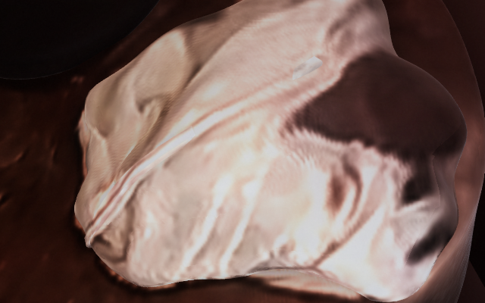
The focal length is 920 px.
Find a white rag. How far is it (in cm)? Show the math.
Location: (283, 85)
Edges: (90, 132), (460, 156)
Span in the image = √((460 − 90)² + (156 − 132)²) = 371 px
Real span ≈ 20.4 cm
Depth = focal length × real span / span in the image = 920 × 20.4 / 371 = 50.6 cm
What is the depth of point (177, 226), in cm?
46.0
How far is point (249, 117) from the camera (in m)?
0.472
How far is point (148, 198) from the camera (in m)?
0.458
